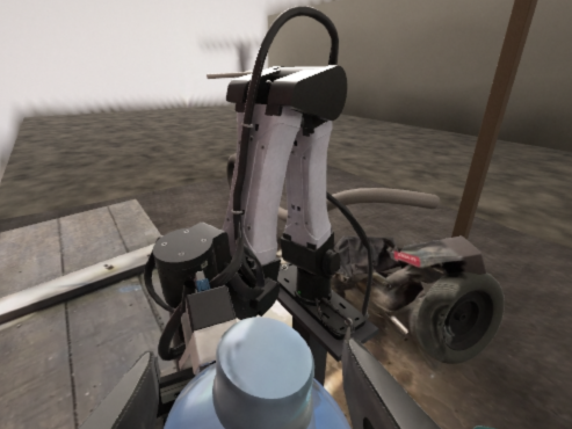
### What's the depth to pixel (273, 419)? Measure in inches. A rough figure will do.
Approximately 3 inches

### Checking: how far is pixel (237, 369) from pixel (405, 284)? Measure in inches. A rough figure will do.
Approximately 51 inches

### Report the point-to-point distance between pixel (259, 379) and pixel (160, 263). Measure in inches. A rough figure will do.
Approximately 8 inches

